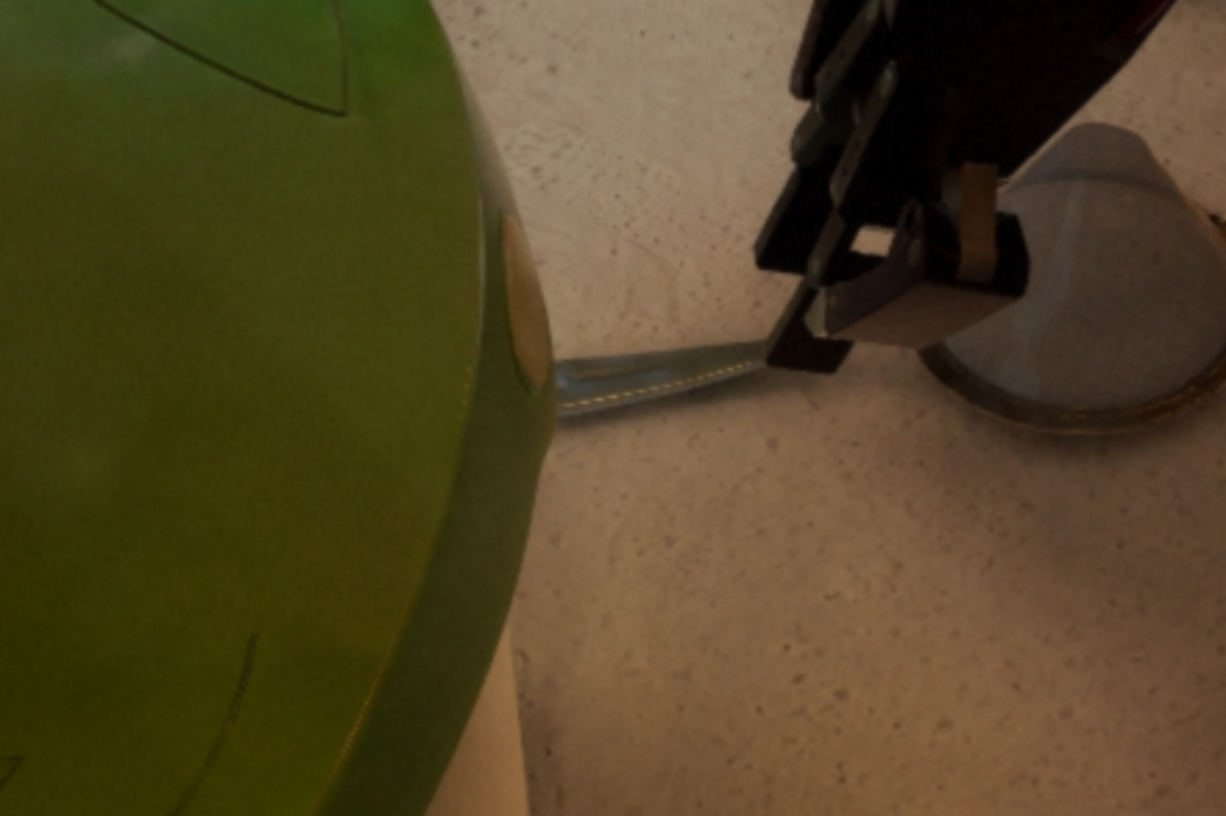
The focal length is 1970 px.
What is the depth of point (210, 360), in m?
0.305
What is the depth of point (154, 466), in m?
0.291
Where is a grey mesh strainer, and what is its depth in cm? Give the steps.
Pixel: (1188, 291)
Opposite edges: (1061, 433), (1192, 199)
Span in pixels = √((1192 - 1061)² + (433 - 199)²) = 268 px
Real span ≈ 7.2 cm
Depth = focal length × real span / span in pixels = 1970 × 7.2 / 268 = 52.9 cm
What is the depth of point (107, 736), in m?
0.263
